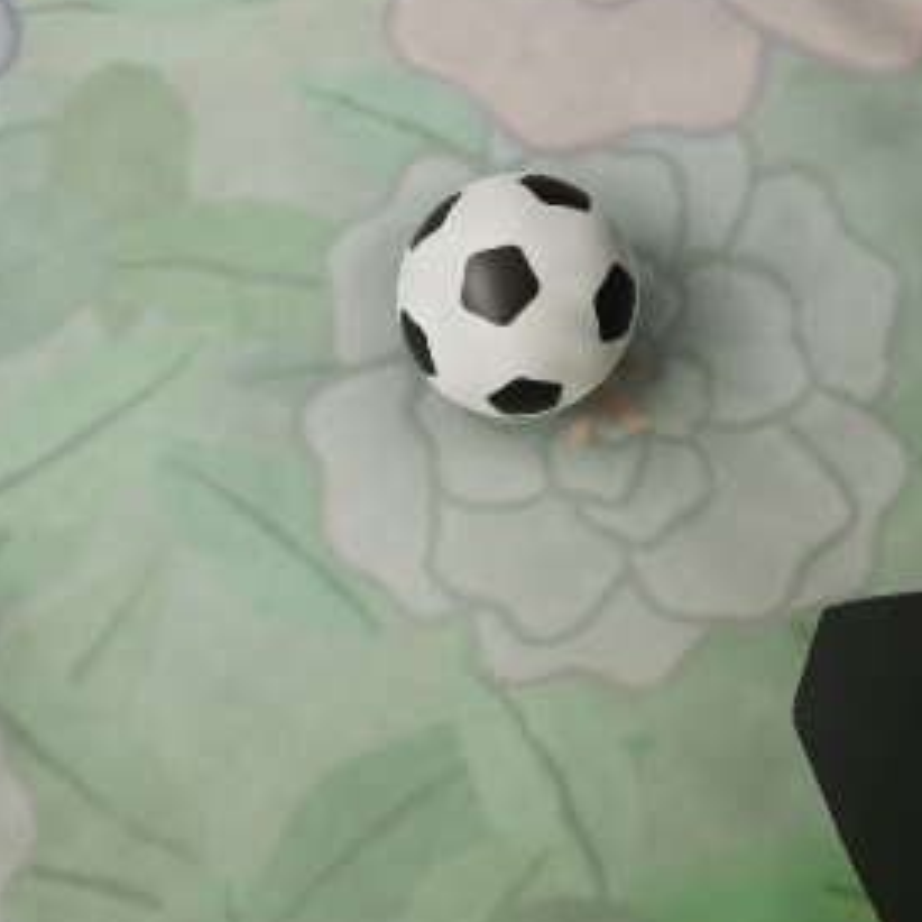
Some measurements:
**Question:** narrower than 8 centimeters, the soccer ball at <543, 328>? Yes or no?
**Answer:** yes

